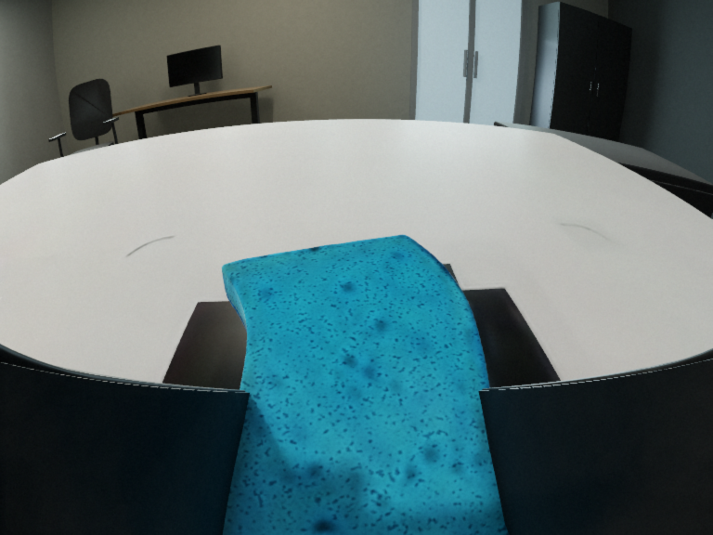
<question>Please tell me the depth of the spot at (528,243) as seen from the camera. Measure in mm. Leave out the unit.</question>
<answer>205</answer>
<question>Please report the distance between the lens and the spot at (425,275). Measure in mm. Leave out the unit.</question>
<answer>108</answer>
<question>Pick the farther one: the spot at (376,383) or the spot at (532,250).</question>
<answer>spot at (532,250)</answer>
<question>In terms of distance from the camera, does the spot at (26,215) exceed the spot at (80,286)? (yes/no)</question>
<answer>yes</answer>
